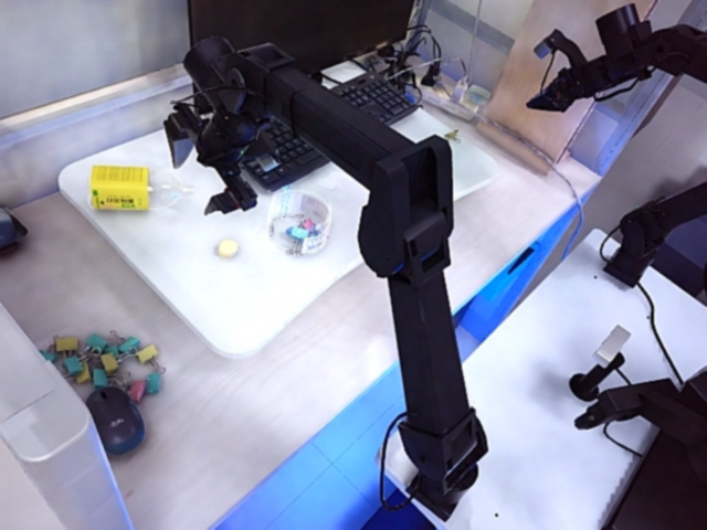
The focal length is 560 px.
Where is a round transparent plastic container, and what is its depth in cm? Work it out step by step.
Location: (280, 236)
Opposite edges: (294, 255), (303, 184)
Size in the image = √((303 − 294)² + (255 − 184)²) = 72 px
Real size ≈ 11.9 cm
Depth = focal length × real size ÷ size in the image = 560 × 11.9 ÷ 72 = 92.6 cm
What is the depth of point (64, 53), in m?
0.826
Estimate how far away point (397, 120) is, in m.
1.176
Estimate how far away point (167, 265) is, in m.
0.833
